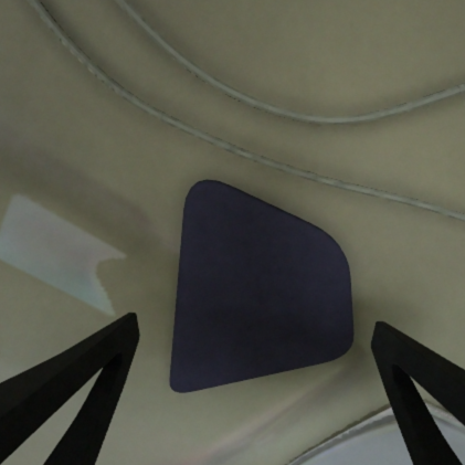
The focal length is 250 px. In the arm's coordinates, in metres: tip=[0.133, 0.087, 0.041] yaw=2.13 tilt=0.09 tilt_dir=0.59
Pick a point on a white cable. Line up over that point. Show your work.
White cable: at (357, 188)
Where the gripper would land: (252, 287)
Offset right in the image ≈ 0.041 m
Offset up in the image ≈ 0.054 m
Image right, in the arm's axes = (cos(yaw), sin(yaw)) = (cos(2.13), sin(2.13)) = (-0.531, 0.848)
Image up, in the arm's axes = (-sin(yaw), cos(yaw)) = (-0.848, -0.531)
Move = offset right × image right + offset up × image up = 0.041 × (-0.531, 0.848) + 0.054 × (-0.848, -0.531) = (-0.068, 0.006) m
Target = tip + move = (0.133, 0.087) + (-0.068, 0.006) = (0.065, 0.093) m
Distance to move = √((-0.068)² + 0.006²) = 0.068 m
Lined up before moving (within 0.02 m)? 0.068 ≥ 0.02, so no
